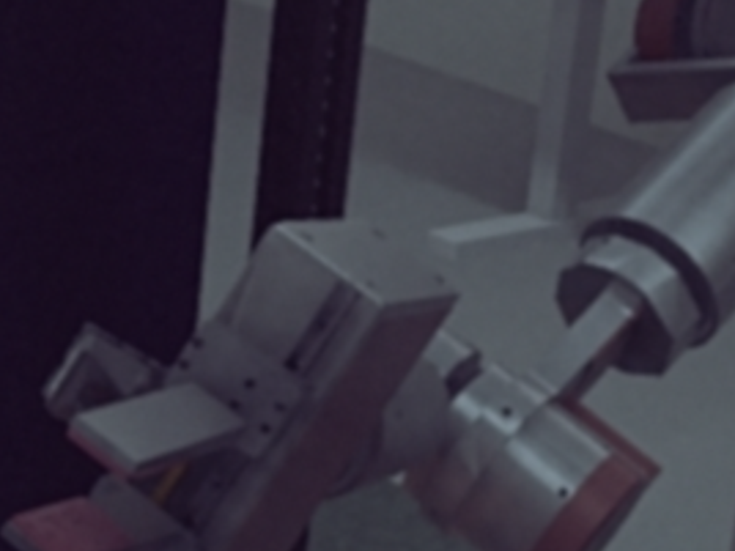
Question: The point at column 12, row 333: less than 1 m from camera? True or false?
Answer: False

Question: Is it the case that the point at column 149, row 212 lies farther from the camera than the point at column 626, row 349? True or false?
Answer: True

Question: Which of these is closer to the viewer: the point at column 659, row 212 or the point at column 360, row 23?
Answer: point at column 659, row 212

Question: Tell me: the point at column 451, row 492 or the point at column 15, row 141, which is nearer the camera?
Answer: point at column 451, row 492

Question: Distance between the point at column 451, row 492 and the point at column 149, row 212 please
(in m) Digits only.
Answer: 1.34

